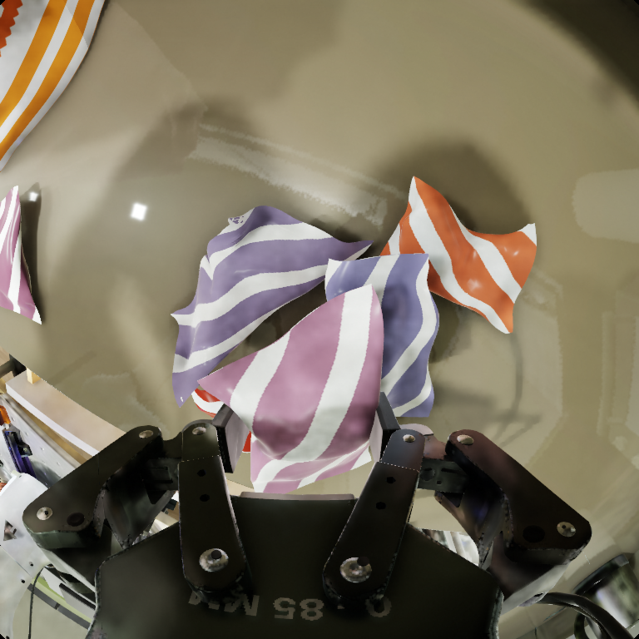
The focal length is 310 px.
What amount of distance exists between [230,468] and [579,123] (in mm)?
298

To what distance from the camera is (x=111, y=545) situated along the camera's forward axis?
49 millimetres

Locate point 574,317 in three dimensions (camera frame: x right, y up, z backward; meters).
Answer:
(0.191, 0.002, -0.176)

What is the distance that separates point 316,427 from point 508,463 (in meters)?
0.068

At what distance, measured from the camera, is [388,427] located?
0.341ft

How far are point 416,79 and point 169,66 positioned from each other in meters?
0.158

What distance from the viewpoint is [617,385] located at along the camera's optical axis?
0.630ft

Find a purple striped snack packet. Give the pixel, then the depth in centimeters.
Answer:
(269,269), 14.7 centimeters

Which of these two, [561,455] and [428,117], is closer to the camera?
[428,117]

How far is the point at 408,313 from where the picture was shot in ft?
0.435

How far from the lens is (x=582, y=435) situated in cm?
20.9

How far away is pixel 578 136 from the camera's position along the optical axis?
0.448 feet

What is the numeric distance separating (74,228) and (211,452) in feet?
0.667

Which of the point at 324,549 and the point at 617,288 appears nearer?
the point at 324,549

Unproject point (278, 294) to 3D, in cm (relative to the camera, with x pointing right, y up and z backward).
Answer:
(-2.0, 1.2, -15.0)

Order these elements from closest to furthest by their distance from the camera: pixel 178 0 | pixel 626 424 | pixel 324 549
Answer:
pixel 324 549
pixel 178 0
pixel 626 424

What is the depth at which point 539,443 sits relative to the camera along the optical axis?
0.691 ft

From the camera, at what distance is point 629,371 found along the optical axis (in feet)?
0.615
